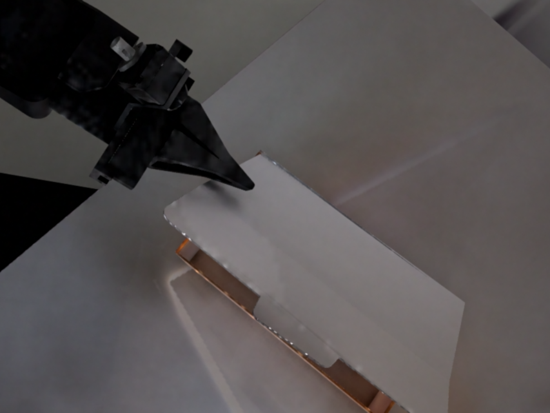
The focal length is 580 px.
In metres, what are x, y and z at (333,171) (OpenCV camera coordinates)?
(0.060, -0.036, 0.593)

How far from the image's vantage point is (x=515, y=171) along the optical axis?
59.8cm

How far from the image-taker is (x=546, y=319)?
0.562 meters

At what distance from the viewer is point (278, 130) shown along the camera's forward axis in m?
0.602

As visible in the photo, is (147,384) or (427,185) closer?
(147,384)

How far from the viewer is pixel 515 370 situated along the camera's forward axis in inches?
21.62

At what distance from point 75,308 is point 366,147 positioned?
12.99 inches

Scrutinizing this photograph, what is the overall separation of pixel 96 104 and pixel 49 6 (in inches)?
2.55

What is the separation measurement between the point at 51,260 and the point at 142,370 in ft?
0.459

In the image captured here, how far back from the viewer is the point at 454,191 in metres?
0.591

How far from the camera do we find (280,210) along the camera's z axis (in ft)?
1.498

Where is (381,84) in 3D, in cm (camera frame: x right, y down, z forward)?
(11.3, -12.9, 61.8)

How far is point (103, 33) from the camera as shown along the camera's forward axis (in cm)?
36.5

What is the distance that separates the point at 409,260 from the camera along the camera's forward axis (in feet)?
1.876

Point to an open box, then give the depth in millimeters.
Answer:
(276, 239), 417 millimeters

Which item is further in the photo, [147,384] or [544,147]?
[544,147]

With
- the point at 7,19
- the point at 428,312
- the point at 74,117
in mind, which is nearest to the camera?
the point at 7,19

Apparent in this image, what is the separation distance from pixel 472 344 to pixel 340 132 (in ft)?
0.802
